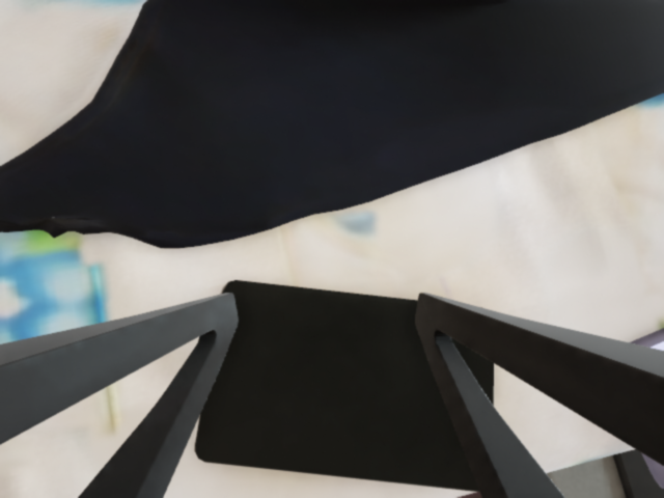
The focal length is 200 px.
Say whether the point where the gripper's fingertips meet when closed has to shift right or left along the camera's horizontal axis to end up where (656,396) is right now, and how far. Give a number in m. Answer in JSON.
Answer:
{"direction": "right", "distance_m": 0.038}

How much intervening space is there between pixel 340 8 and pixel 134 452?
218 mm

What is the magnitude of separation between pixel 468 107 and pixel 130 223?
19.9 cm

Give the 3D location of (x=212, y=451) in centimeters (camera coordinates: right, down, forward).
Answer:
(-5.8, 9.8, 9.5)

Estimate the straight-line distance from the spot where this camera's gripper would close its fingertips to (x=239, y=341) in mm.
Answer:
56

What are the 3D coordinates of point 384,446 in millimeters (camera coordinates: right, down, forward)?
(26, 97, 97)

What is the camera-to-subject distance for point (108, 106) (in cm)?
10.9

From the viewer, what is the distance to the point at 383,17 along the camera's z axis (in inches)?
4.85

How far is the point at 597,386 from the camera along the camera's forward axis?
2.7 cm

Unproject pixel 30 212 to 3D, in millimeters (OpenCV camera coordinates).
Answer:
(-159, -19, 105)

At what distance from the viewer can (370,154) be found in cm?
11.2

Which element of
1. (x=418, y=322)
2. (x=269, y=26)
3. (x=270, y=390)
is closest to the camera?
(x=418, y=322)

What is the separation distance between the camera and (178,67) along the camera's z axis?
4.47 inches

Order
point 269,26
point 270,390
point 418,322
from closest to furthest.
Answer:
1. point 418,322
2. point 270,390
3. point 269,26

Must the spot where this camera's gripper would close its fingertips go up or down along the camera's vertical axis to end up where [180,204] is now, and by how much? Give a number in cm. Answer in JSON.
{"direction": "up", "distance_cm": 4.7}

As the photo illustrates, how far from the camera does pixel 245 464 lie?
9.5 cm

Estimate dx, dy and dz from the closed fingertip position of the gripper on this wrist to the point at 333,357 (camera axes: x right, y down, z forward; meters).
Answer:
(0.003, 0.032, 0.021)

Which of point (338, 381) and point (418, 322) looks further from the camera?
point (338, 381)

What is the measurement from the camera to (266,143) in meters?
0.111

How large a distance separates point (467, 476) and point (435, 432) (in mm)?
24

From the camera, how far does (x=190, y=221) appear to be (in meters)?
0.106

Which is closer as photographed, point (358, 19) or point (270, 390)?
point (270, 390)

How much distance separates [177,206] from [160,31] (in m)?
0.106

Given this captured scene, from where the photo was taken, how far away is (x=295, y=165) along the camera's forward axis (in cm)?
11.0

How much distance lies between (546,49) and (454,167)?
93 mm

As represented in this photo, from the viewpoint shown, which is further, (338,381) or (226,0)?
(226,0)

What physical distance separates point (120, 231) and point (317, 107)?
127mm
